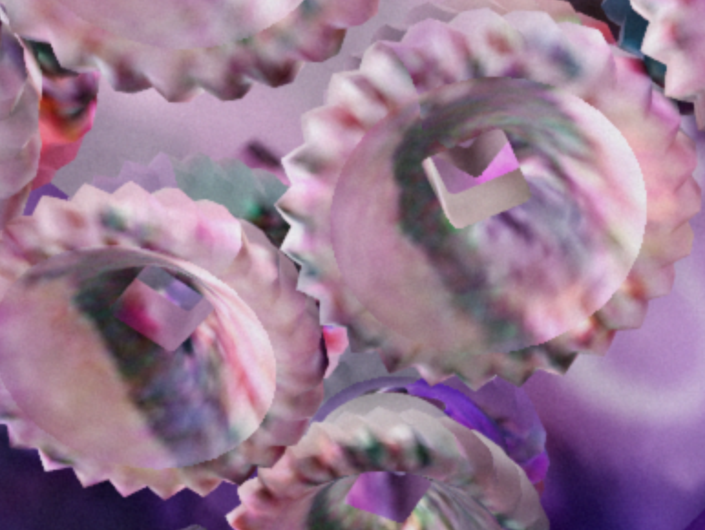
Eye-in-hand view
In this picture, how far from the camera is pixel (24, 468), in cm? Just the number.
15.2
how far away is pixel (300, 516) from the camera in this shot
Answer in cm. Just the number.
15.6
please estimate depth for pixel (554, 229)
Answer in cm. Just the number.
12.5
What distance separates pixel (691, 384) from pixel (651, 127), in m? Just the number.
0.093
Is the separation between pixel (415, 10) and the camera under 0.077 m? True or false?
false
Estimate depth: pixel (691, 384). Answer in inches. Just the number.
7.0
